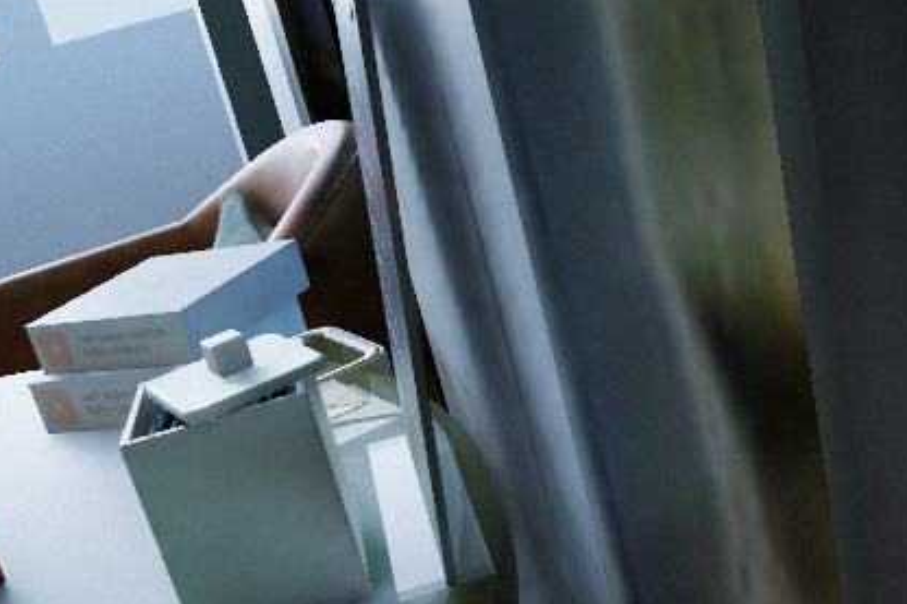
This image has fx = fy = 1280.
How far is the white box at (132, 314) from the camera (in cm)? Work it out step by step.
Real size ~ 16.0 cm
Edge pixels: (26, 329), (300, 293)
Size in the image = sqrt((300 - 26)**2 + (329 - 293)**2) = 276 px
Depth = focal length * real size / size in the image = 1280 * 16.0 / 276 = 74.2 cm
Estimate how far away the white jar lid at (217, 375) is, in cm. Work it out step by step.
Real size ~ 5.7 cm
Edge pixels: (157, 401), (294, 342)
Size in the image = sqrt((294 - 157)**2 + (401 - 342)**2) = 149 px
Depth = focal length * real size / size in the image = 1280 * 5.7 / 149 = 49.0 cm
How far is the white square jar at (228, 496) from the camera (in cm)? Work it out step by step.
Real size ~ 7.8 cm
Edge pixels: (148, 522), (342, 461)
Size in the image = sqrt((342 - 148)**2 + (522 - 461)**2) = 203 px
Depth = focal length * real size / size in the image = 1280 * 7.8 / 203 = 49.2 cm
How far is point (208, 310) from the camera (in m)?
0.711
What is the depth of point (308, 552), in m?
0.472
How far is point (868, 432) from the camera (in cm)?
40.4
